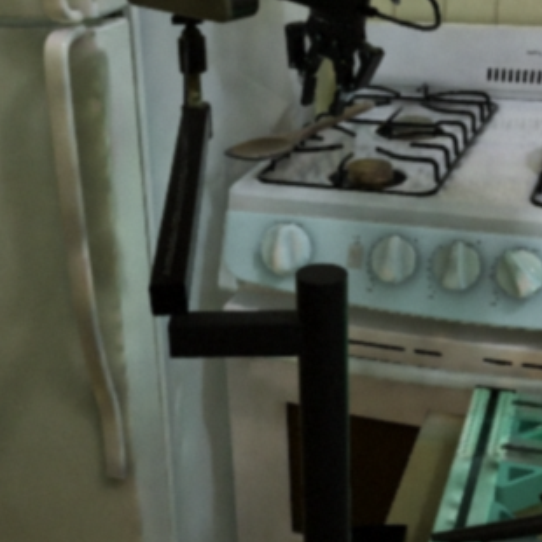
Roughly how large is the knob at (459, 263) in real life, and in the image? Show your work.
Actual span ≈ 5.2 cm
Edges: (440, 283), (473, 250)
Span in the image = √((473 − 440)² + (283 − 250)²) = 47 px
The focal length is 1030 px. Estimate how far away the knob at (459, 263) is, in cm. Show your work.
Depth = focal length × actual span ÷ span in the image = 1030 × 5.2 ÷ 47 = 114.0 cm
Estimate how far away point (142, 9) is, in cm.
110.7
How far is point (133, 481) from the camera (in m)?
1.19
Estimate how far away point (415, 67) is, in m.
1.66
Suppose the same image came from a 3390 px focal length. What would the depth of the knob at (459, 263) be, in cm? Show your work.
Depth = focal length × actual span ÷ span in the image = 3390 × 5.2 ÷ 47 = 375.1 cm
